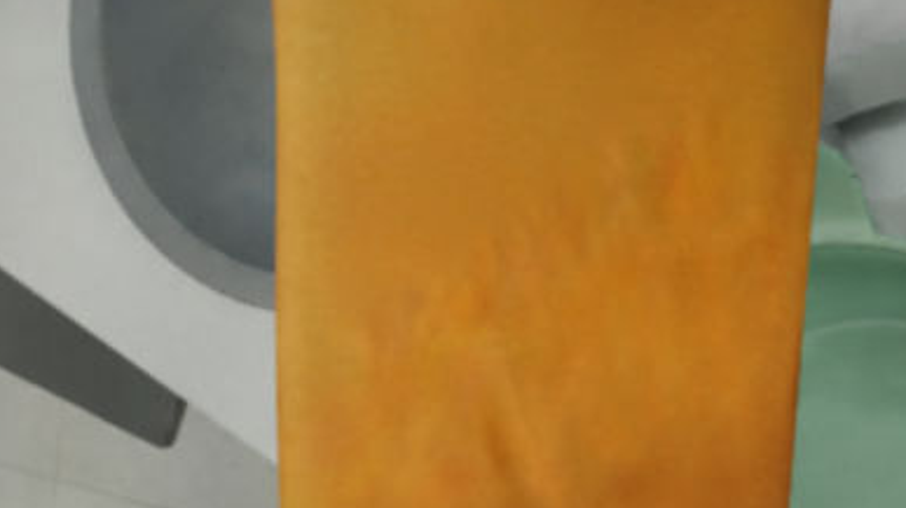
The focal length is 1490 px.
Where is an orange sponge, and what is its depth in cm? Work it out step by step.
Pixel: (488, 492)
Endpoints: (276, 397), (798, 397)
Apparent size = 798 - 276 = 522 px
Real size ≈ 5.0 cm
Distance = focal length * real size / apparent size = 1490 * 5.0 / 522 = 14.3 cm
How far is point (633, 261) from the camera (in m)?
0.146
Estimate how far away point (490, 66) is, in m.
0.150
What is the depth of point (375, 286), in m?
0.142
